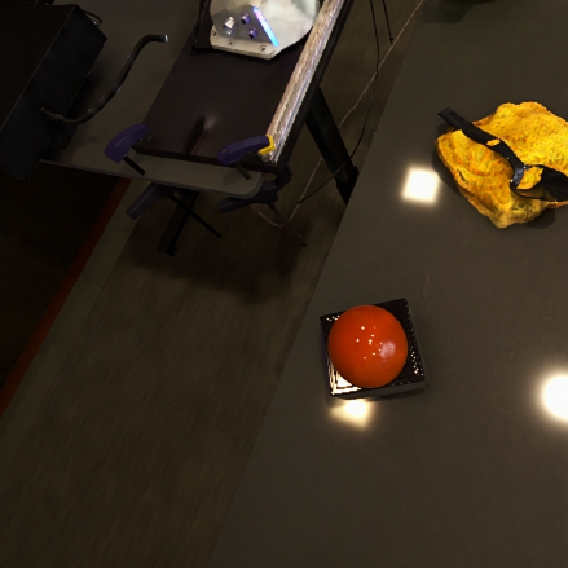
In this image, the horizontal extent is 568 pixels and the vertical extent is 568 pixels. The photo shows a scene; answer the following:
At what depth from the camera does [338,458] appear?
1.763 feet

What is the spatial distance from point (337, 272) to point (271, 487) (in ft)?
0.948

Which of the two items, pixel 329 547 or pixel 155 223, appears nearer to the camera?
pixel 329 547

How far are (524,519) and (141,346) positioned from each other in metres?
1.649

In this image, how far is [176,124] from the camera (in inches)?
32.04

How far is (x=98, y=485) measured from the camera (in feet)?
5.690

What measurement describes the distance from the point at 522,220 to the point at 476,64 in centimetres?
28.6

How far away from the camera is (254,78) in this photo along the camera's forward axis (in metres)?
0.779

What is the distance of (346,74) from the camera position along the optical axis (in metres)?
1.927

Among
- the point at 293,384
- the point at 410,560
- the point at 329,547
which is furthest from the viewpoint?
the point at 293,384

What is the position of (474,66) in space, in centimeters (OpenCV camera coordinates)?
(30.0, -34.3, 63.6)

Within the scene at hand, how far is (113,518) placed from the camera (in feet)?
5.472

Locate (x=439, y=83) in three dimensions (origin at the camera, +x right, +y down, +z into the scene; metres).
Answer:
(0.249, -0.321, 0.651)

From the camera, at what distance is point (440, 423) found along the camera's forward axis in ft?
1.650

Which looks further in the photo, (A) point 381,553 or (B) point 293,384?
(B) point 293,384

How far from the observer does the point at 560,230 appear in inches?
20.18

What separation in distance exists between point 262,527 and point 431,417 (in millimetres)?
244

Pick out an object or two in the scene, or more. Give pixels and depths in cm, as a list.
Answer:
- dark utensil (554, 180): 48.4 cm
- black box (381, 344): 44.7 cm
- yellow cloth (493, 197): 52.5 cm
